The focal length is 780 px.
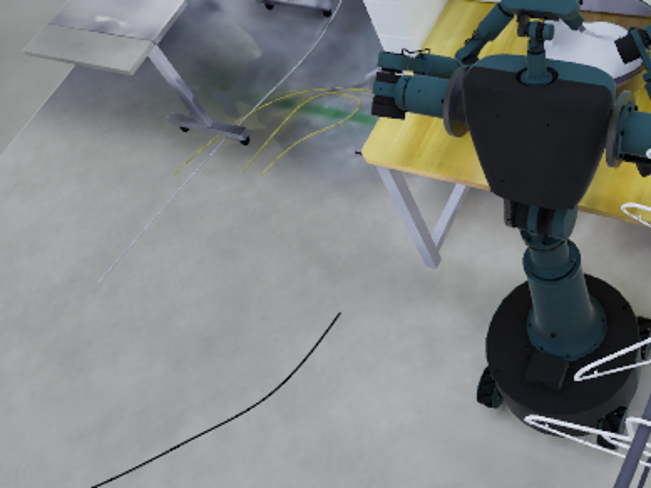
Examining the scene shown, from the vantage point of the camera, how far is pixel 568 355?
91.26 inches

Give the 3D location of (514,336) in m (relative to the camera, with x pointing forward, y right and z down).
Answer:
(2.426, 0.601, 0.297)

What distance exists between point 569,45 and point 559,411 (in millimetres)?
1071

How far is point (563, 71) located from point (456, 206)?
1.39 meters

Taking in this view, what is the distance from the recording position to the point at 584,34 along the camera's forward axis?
215.0cm

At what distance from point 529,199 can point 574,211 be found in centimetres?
16.9

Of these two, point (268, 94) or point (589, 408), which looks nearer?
point (589, 408)

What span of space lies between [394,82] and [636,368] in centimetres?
118.5

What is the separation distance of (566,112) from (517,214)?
36.9 centimetres

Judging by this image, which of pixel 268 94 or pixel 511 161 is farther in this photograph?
pixel 268 94

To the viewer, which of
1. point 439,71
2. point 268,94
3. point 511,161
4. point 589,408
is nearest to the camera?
point 511,161

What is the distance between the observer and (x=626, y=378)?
2224 mm

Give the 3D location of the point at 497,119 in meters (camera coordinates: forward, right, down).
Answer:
(1.658, 0.375, -0.272)

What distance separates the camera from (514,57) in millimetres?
1707

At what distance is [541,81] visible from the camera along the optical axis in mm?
1612

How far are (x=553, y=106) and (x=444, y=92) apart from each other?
0.30 meters

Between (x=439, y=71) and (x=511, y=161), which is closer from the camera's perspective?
(x=511, y=161)

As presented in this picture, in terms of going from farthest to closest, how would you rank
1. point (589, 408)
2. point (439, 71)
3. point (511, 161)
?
1. point (589, 408)
2. point (439, 71)
3. point (511, 161)

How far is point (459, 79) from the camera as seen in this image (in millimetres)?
1739

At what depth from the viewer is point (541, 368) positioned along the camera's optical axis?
7.535ft

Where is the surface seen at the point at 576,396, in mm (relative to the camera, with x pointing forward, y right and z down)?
(2252, 747, 458)

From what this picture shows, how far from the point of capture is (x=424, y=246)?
2.85 m

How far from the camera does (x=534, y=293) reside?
2130 millimetres
